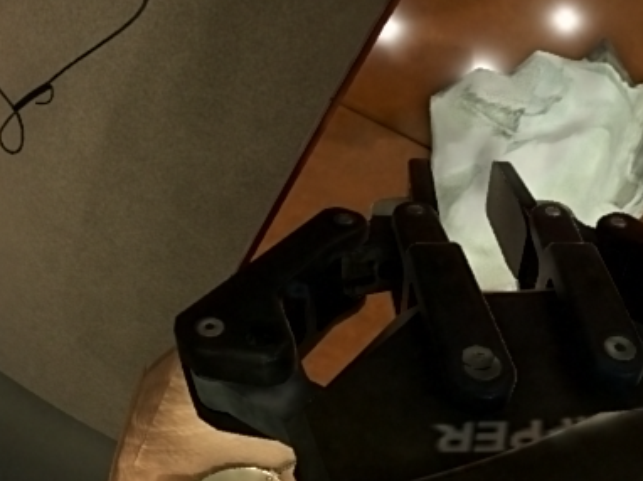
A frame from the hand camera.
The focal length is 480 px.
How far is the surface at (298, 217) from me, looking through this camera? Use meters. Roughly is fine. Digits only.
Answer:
0.22
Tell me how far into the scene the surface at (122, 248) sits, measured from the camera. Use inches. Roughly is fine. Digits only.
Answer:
47
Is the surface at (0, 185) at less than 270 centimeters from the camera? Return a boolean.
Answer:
True
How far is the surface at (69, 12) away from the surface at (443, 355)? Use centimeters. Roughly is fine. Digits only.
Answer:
111
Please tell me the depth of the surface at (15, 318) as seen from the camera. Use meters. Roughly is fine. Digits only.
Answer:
1.37
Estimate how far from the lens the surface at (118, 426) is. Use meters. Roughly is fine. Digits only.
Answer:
1.62
